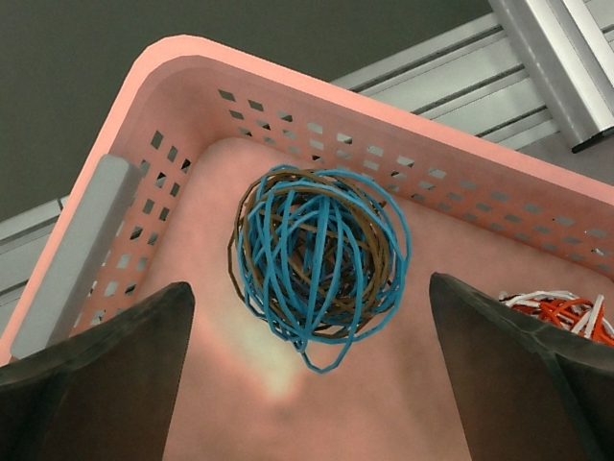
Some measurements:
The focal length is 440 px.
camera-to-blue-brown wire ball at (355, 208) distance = 19.3 cm
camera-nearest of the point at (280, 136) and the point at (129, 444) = The point at (129, 444)
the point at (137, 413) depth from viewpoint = 10.6 cm
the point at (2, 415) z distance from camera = 6.6 cm
